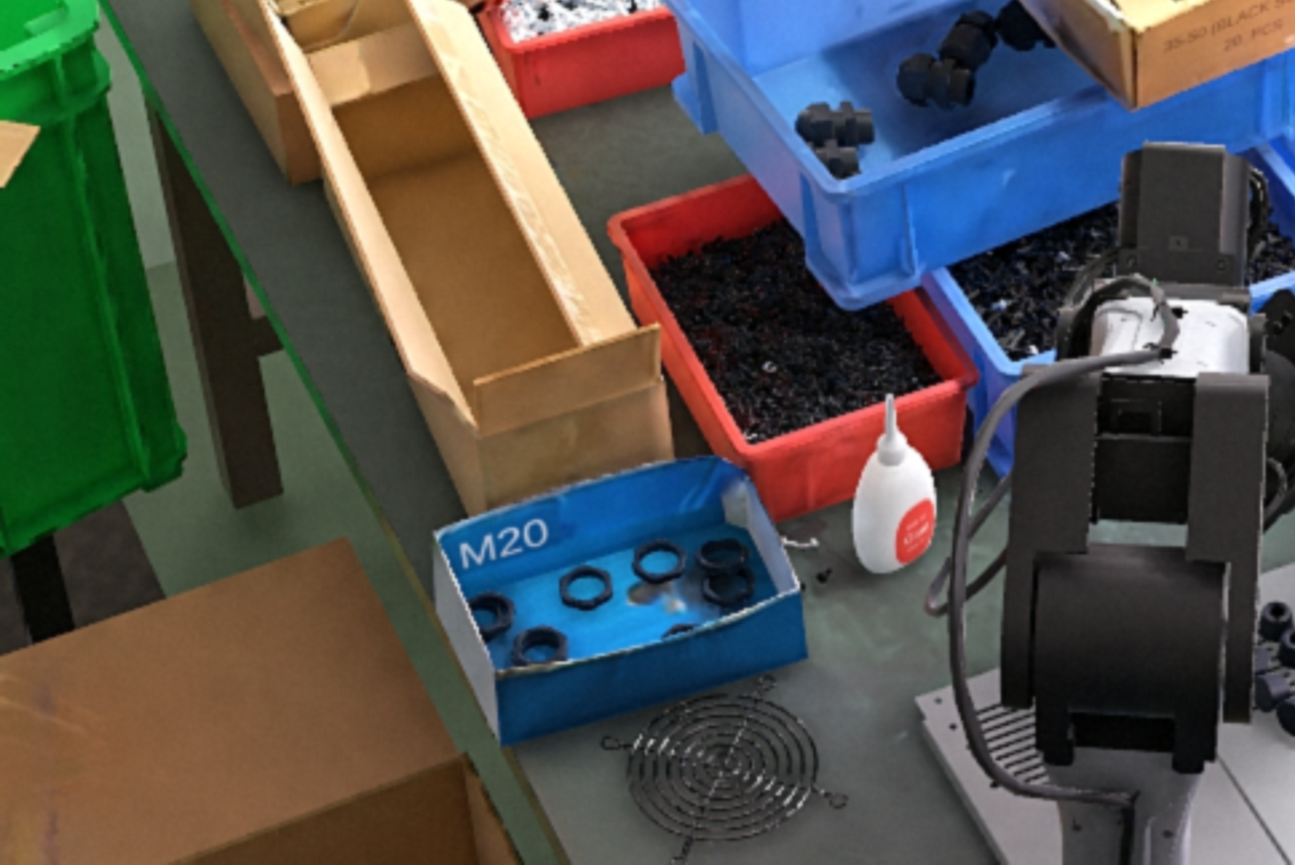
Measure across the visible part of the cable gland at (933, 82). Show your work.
Actual size: about 4.2 cm
Endpoints: (896, 74), (973, 91)
Size in pixels = sqrt((973 - 896)^2 + (91 - 74)^2) = 79 px
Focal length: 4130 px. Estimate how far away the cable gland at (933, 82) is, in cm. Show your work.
Distance from the camera = focal length * actual size / size in pixels = 4130 * 4.2 / 79 = 219.6 cm
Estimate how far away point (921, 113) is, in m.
2.176
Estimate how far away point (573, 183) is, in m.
2.279
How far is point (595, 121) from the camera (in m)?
2.318
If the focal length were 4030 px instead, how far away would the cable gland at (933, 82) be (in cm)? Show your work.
Distance from the camera = focal length * actual size / size in pixels = 4030 * 4.2 / 79 = 214.3 cm
